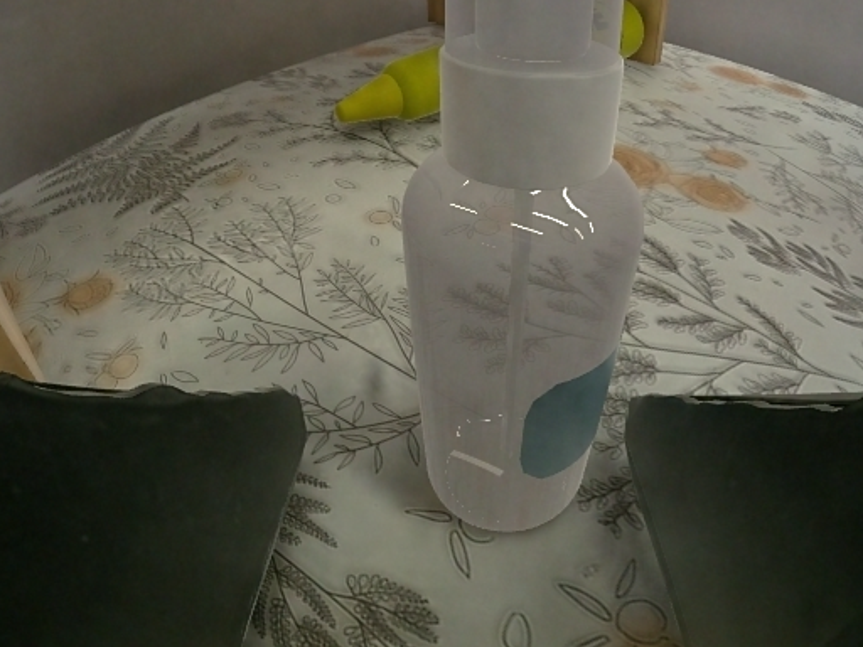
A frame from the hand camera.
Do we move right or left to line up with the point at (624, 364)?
right

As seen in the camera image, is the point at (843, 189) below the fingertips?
no

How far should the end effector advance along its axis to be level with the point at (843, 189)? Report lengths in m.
0.132

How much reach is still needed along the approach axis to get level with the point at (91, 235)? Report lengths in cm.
9.0

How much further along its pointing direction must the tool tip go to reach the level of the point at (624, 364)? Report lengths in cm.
2.8

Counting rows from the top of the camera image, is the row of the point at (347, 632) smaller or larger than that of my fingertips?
larger

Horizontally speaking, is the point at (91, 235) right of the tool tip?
no

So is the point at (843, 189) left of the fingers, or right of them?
right

